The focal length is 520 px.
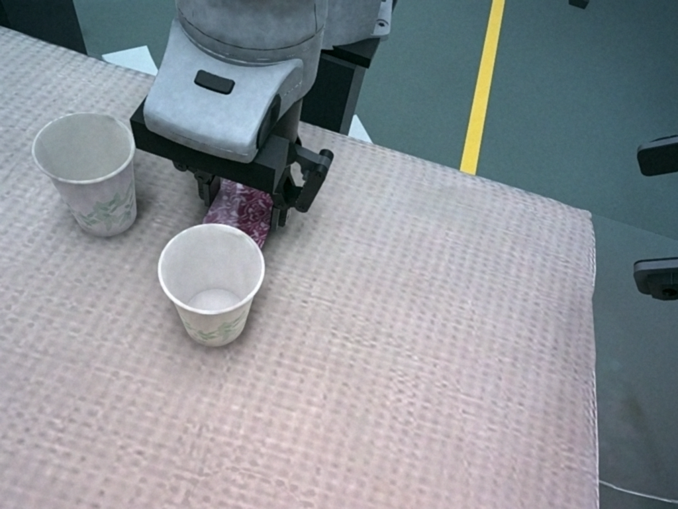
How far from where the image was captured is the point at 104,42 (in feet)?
5.028

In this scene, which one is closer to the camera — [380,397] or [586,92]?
[380,397]

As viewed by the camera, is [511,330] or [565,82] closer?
[511,330]

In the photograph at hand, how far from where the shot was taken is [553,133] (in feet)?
5.517

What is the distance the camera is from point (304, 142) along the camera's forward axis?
55.8 centimetres

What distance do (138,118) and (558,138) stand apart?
1627mm

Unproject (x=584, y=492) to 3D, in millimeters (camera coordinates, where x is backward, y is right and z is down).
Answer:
(-414, 197, 190)

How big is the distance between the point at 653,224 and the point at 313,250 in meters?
1.432

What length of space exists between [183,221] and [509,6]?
6.552 ft

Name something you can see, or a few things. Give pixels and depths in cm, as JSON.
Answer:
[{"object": "white paper cup", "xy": [206, 258], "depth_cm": 40.5}]

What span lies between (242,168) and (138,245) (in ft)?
0.641

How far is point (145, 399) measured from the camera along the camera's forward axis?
39.2 cm

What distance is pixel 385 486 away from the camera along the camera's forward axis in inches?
15.34

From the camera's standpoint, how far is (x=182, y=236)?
370mm

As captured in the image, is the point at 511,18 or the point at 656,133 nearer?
the point at 656,133

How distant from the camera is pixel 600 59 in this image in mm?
1954

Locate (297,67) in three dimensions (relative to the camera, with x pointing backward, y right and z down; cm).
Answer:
(-29.9, -2.4, -10.8)

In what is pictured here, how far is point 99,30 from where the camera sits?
155.5 cm
